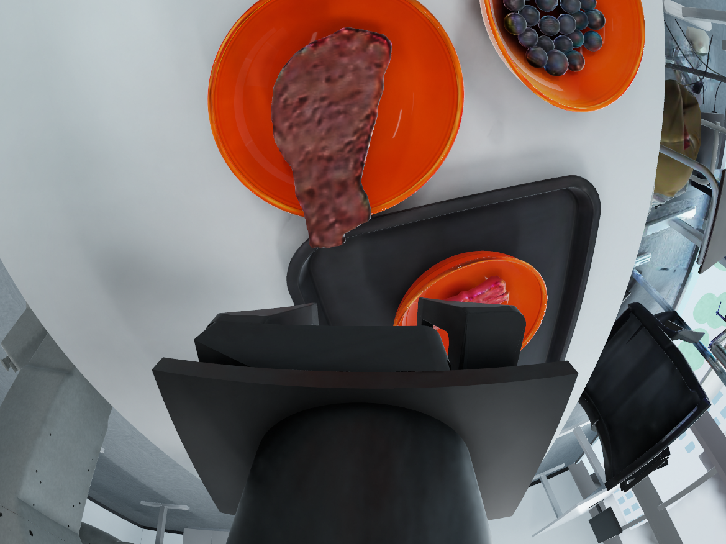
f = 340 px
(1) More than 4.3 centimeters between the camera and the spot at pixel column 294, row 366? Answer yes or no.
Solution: yes
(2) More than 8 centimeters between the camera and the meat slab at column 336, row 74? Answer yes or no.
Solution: yes
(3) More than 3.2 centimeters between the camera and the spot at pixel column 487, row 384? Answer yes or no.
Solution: yes
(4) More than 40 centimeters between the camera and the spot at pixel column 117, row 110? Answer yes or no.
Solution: no
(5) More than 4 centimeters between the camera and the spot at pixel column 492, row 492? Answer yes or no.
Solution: yes
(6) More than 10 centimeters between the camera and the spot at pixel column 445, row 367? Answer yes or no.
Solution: no
